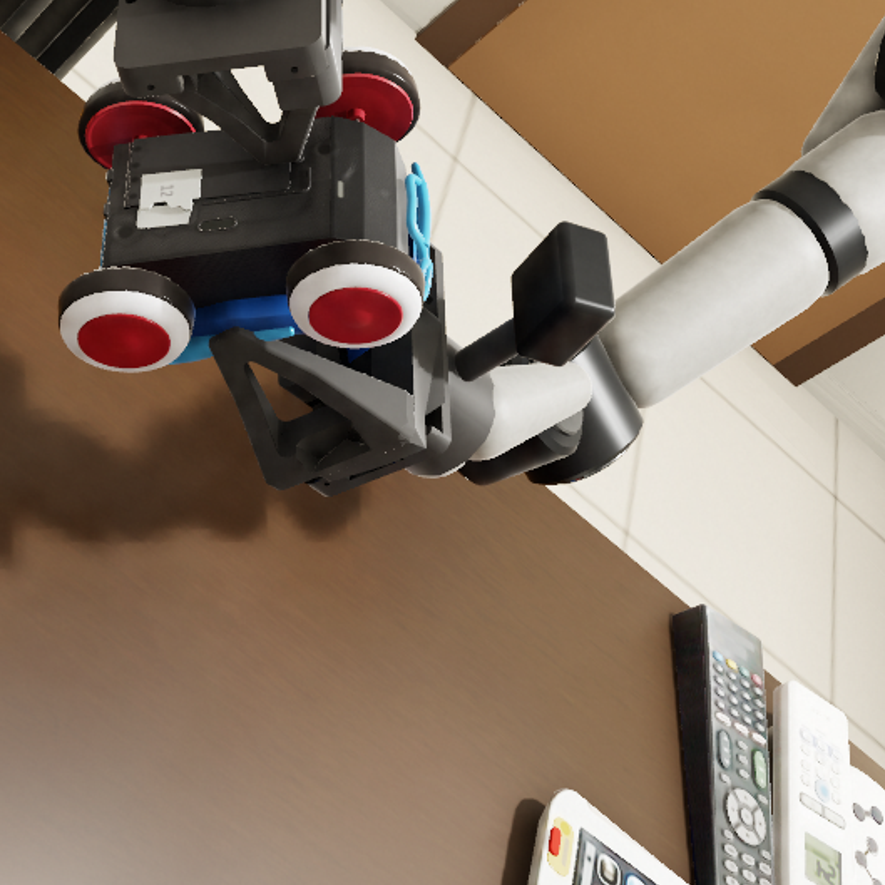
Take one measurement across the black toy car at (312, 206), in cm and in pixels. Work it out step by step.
Actual size ≈ 12.0 cm
Endpoints: (104, 216), (429, 201)
Size in the image = √((429 - 104)² + (216 - 201)²) = 325 px
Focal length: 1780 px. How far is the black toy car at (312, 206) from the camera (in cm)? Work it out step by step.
Depth = focal length × actual size / size in the image = 1780 × 12.0 / 325 = 65.7 cm
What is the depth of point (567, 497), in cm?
253.8
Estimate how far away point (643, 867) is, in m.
0.916
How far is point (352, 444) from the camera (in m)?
0.688
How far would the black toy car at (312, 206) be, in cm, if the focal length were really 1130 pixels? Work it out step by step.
Depth = focal length × actual size / size in the image = 1130 × 12.0 / 325 = 41.7 cm
